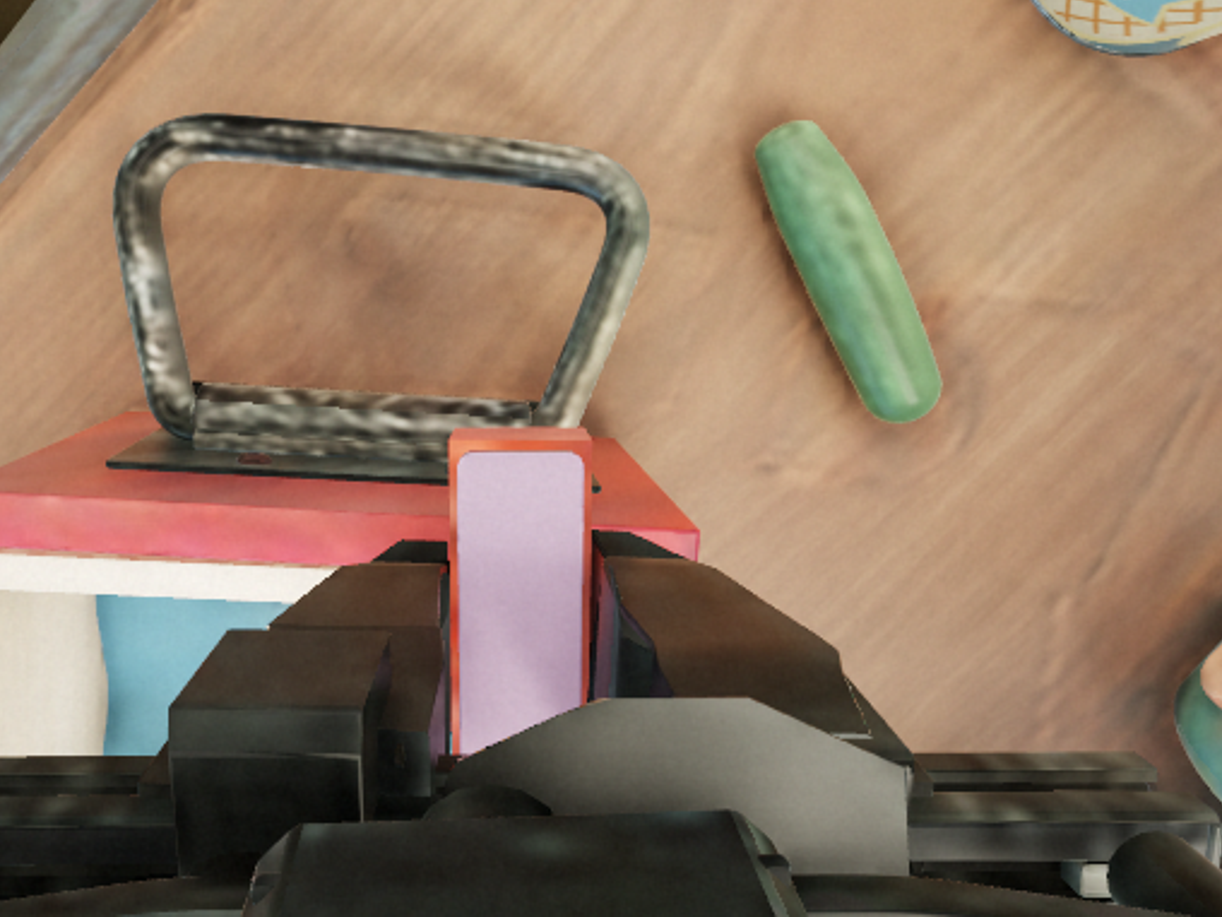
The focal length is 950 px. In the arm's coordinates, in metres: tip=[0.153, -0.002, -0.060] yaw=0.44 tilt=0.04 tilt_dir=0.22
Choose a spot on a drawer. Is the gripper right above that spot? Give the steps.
Drawer: pixel (280, 530)
Where the gripper would land: (509, 557)
Error right in the image ~ -0.034 m
Error up in the image ~ 0.005 m
Image right, in the arm's axes = (cos(yaw), sin(yaw)) = (cos(0.44), sin(0.44)) = (0.905, 0.426)
Image up, in the arm's axes = (-sin(yaw), cos(yaw)) = (-0.426, 0.905)
Move = error right * image right + error up * image up = -0.034 * (0.905, 0.426) + 0.005 * (-0.426, 0.905) = (-0.033, -0.010) m
Goal = tip + move = (0.153, -0.002) + (-0.033, -0.010) = (0.120, -0.012) m
Distance to move = sqrt((-0.033)**2 + (-0.010)**2) = 0.034 m
Lined up (within 0.02 m)? 0.034 >= 0.02, so no
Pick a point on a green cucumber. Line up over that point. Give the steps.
Green cucumber: pixel (862, 326)
Where the gripper would land: (509, 557)
Error right in the image ~ 0.081 m
Error up in the image ~ 0.031 m
Image right, in the arm's axes = (cos(yaw), sin(yaw)) = (cos(0.44), sin(0.44)) = (0.905, 0.426)
Image up, in the arm's axes = (-sin(yaw), cos(yaw)) = (-0.426, 0.905)
Move = error right * image right + error up * image up = 0.081 * (0.905, 0.426) + 0.031 * (-0.426, 0.905) = (0.060, 0.063) m
Goal = tip + move = (0.153, -0.002) + (0.060, 0.063) = (0.213, 0.061) m
Distance to move = sqrt(0.060**2 + 0.063**2) = 0.087 m
Lined up already (within 0.02 m)? 0.087 >= 0.02, so no
